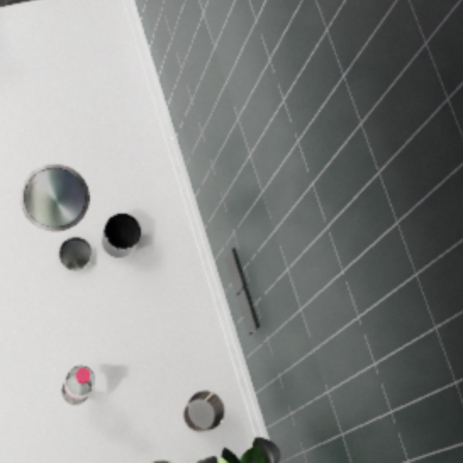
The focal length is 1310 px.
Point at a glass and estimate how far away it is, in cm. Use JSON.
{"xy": [207, 407], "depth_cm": 292.4}
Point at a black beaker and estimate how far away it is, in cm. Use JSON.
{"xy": [119, 228], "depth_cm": 305.9}
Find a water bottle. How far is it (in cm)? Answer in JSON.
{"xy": [77, 394], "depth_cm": 274.9}
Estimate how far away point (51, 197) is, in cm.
307.4
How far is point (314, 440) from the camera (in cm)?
251.6
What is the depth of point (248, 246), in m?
2.68
